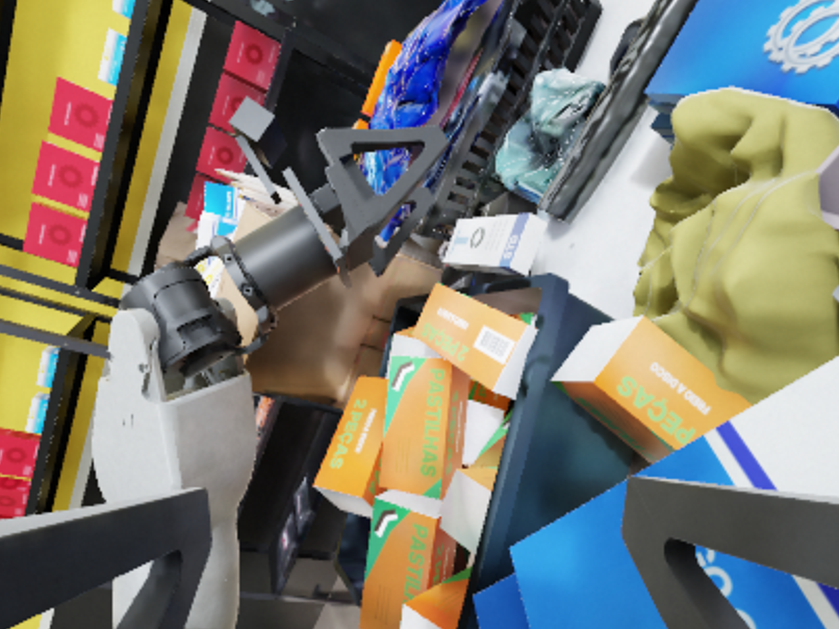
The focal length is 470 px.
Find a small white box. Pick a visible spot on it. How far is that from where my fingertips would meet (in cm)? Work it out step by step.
Where the fingertips would meet: pixel (415, 512), depth: about 10.1 cm
Small white box: pixel (506, 248), depth: about 42.6 cm
Forward = object depth - fingertip depth = 42.6 - 10.1 = 32.5 cm
Right of the fingertips: about 10.7 cm
Down from the fingertips: about -14.2 cm
Straight-line distance = sqrt(forward^2 + right^2 + down^2) = sqrt(32.5^2 + 10.7^2 + (-14.2)^2) = 37.0 cm
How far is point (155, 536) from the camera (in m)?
0.077
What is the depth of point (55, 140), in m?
1.434
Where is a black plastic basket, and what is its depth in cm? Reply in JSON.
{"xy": [588, 23], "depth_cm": 50.3}
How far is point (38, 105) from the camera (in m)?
1.391
